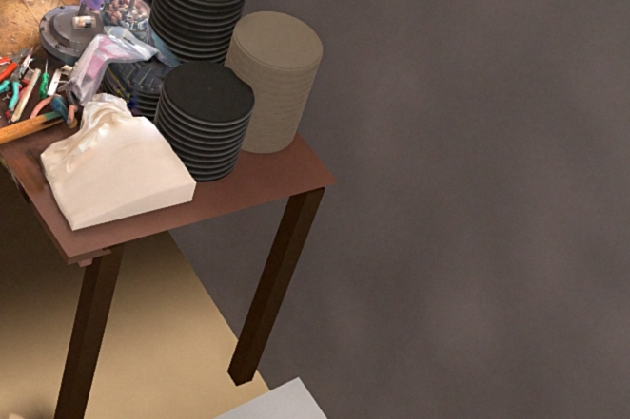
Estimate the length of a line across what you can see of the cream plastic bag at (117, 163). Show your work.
Physical size ≈ 27.0 cm
Endpoints: (58, 205), (161, 134)
Apparent size = √((161 - 58)² + (205 - 134)²) = 125 px
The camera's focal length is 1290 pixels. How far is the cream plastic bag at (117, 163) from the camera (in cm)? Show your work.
Distance = focal length × physical size / apparent size = 1290 × 27.0 / 125 = 278.6 cm
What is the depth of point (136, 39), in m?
2.887
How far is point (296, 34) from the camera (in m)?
2.817
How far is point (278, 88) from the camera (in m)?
2.762
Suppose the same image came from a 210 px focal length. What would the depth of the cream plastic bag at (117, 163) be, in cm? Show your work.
Distance = focal length × physical size / apparent size = 210 × 27.0 / 125 = 45.4 cm
